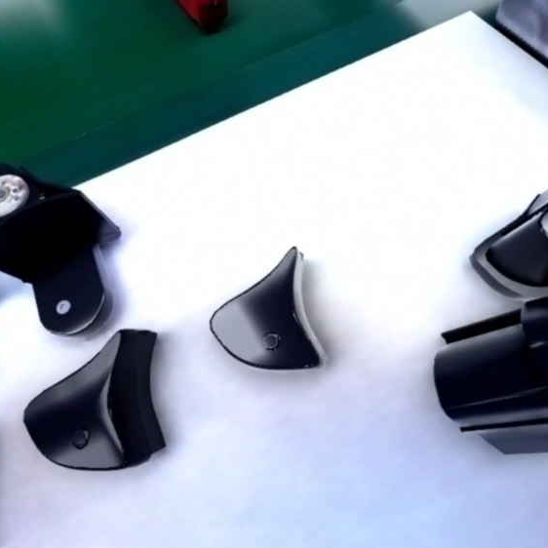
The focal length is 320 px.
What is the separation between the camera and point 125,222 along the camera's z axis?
0.730 feet

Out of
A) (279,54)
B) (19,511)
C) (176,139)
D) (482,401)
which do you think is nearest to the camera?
(482,401)

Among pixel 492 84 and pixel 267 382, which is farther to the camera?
pixel 492 84

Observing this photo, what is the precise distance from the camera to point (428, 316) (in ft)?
0.663

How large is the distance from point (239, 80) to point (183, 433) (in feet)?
0.903

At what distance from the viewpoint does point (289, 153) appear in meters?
0.242

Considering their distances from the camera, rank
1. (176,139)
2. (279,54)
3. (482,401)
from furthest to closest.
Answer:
1. (279,54)
2. (176,139)
3. (482,401)

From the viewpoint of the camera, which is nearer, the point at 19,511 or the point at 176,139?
the point at 19,511

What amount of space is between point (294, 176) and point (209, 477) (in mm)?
198

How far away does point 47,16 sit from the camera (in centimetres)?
32.4

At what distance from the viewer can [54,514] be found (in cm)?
16.7

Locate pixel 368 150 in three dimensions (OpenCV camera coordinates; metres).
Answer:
(0.070, -0.093, 0.242)

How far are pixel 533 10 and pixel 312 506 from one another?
380 millimetres

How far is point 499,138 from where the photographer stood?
0.245 meters

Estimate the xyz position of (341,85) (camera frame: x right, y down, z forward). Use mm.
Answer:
(55, -157, 264)

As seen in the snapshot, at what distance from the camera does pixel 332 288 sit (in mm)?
208

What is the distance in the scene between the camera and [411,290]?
20.8 centimetres

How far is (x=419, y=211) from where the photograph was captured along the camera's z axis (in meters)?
0.226

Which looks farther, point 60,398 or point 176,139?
point 176,139

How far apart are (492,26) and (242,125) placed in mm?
245

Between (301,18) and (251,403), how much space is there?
361 mm

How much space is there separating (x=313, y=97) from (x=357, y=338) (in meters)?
0.195

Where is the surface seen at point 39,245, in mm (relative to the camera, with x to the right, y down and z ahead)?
(-140, -17, 181)
